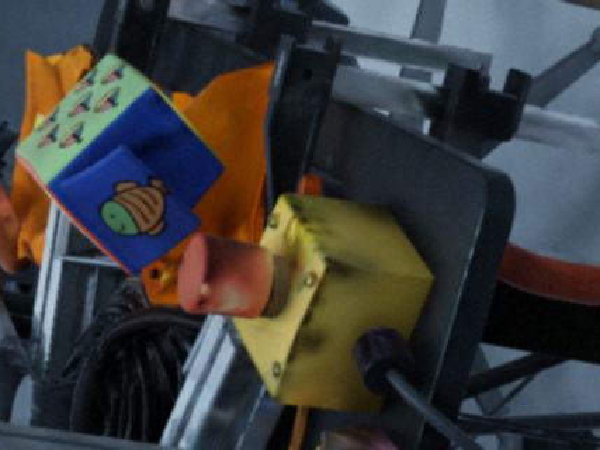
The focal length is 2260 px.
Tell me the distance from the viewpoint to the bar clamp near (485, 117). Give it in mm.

1163 mm

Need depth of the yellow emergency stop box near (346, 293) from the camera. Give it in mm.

1024 mm

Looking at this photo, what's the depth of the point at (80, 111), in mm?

1206 mm

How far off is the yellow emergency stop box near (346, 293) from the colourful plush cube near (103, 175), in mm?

192 mm

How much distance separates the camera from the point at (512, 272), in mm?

1194 mm

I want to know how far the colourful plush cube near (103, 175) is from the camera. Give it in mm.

1161 mm

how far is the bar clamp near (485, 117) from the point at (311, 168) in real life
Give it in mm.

94 mm

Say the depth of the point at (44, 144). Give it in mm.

1207 mm

